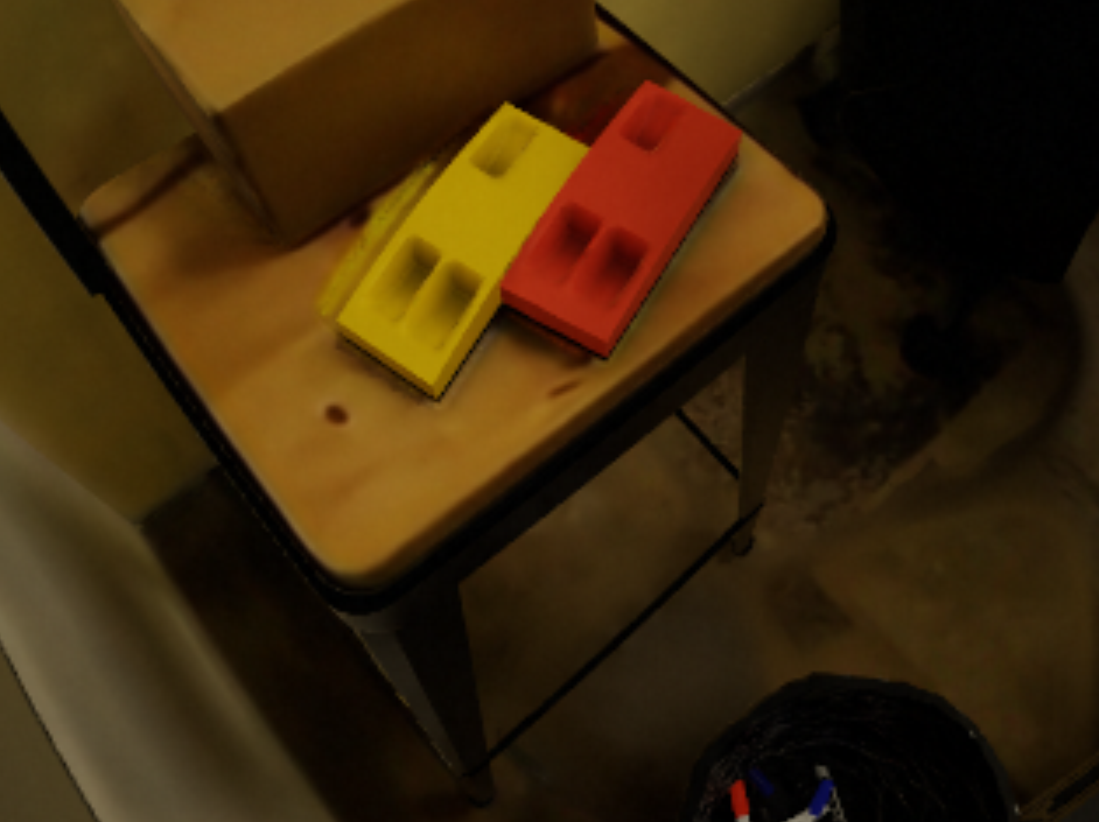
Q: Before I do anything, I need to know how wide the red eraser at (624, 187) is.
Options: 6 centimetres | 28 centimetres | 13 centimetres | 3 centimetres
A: 6 centimetres
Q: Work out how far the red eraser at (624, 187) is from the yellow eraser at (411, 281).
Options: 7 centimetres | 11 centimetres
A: 11 centimetres
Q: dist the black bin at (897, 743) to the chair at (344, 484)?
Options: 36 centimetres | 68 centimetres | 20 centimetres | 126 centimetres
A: 68 centimetres
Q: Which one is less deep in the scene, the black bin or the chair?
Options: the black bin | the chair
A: the chair
